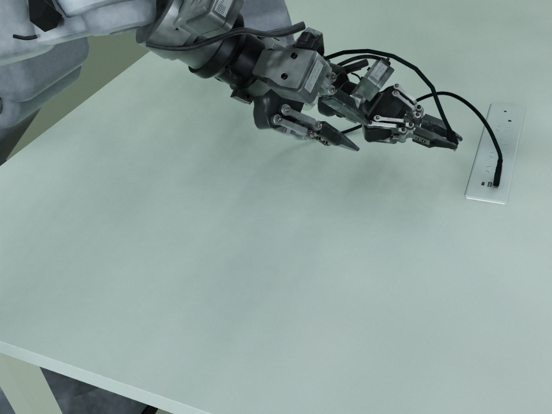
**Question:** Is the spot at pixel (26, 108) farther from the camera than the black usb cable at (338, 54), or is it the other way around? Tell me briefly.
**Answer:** Farther: the spot at pixel (26, 108)

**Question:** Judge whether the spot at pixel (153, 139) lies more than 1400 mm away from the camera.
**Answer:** no

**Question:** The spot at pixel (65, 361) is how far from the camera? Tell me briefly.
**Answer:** The spot at pixel (65, 361) sits about 717 mm away.

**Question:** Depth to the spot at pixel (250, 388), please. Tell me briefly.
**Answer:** The camera is 665 mm from the spot at pixel (250, 388).

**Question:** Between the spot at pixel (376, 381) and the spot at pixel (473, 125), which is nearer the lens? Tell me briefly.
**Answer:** That's the spot at pixel (376, 381).

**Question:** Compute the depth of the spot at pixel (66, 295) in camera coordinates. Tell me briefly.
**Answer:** The spot at pixel (66, 295) sits about 805 mm away.

